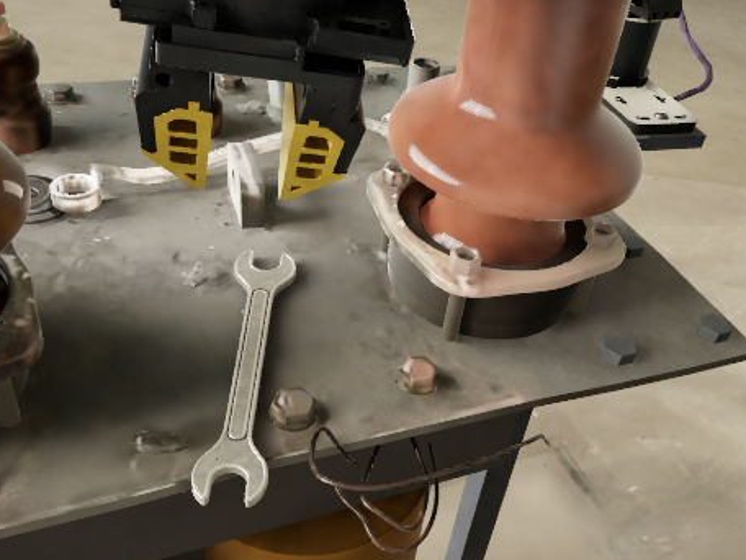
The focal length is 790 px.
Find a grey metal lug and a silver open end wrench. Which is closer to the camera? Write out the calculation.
Grey metal lug: at (249, 184), depth ≈ 46.7 cm
Silver open end wrench: at (234, 438), depth ≈ 35.1 cm
Compare the depths: 35.1 < 46.7
Closer: silver open end wrench
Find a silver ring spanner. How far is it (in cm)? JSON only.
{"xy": [85, 200], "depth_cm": 46.1}
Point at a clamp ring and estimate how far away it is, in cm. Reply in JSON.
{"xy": [545, 284], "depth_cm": 40.3}
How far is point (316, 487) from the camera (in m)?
0.57
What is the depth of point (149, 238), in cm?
46.3
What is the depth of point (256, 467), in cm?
34.1
